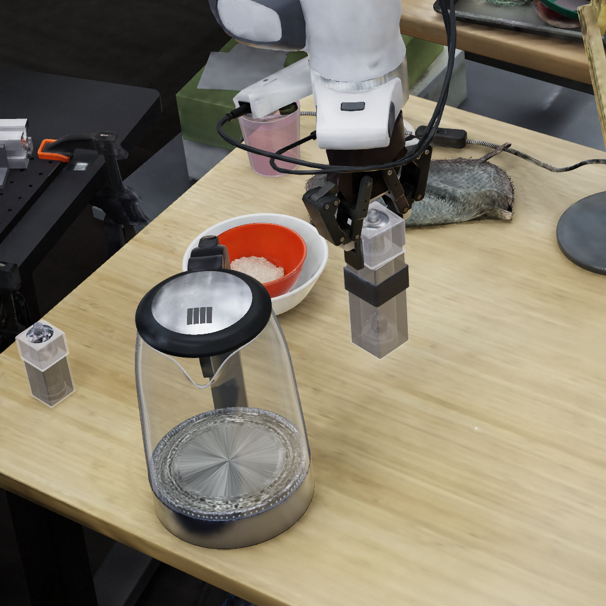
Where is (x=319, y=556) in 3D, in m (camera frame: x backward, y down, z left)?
(-1.879, 0.237, -0.015)

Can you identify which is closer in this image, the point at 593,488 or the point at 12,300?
the point at 593,488

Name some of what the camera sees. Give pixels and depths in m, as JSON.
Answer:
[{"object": "small clear container", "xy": [42, 365], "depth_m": 2.042}, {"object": "clear plastic grinder", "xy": [380, 276], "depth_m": 1.934}, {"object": "clear glass kettle", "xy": [223, 393], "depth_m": 1.788}]

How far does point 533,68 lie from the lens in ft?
8.816

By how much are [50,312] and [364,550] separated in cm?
51.4

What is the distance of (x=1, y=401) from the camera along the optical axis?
6.876 ft

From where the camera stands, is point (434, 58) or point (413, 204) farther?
point (434, 58)

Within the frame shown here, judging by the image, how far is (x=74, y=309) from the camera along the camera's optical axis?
2203mm

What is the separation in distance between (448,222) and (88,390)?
45.4cm

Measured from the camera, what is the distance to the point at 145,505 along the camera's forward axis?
1.954 m

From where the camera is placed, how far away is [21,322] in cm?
232.8

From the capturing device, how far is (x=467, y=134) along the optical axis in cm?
238.7

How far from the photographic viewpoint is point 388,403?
2033 millimetres

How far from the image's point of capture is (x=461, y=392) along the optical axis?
6.679ft

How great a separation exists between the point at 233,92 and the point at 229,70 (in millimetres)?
70

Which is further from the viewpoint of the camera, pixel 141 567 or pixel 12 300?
pixel 141 567

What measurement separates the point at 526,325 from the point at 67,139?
63.1cm

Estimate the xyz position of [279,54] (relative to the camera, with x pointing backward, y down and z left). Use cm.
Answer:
(-357.0, -44.1, 4.1)
